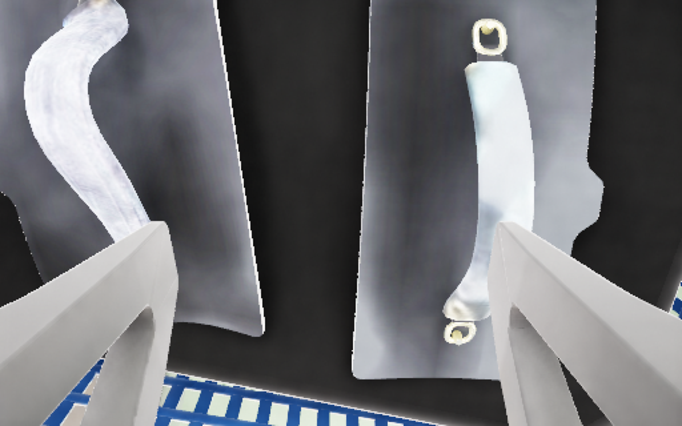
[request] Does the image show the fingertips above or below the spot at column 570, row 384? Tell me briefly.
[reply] The fingertips appear above the spot at column 570, row 384 in the image.
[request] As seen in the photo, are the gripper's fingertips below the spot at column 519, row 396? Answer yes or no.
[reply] No.
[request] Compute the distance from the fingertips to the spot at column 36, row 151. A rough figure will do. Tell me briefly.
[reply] 0.26 m from the fingertips.
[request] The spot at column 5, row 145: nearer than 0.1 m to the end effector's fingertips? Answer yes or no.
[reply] no
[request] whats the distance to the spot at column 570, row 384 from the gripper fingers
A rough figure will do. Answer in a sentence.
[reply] It's 0.35 m.
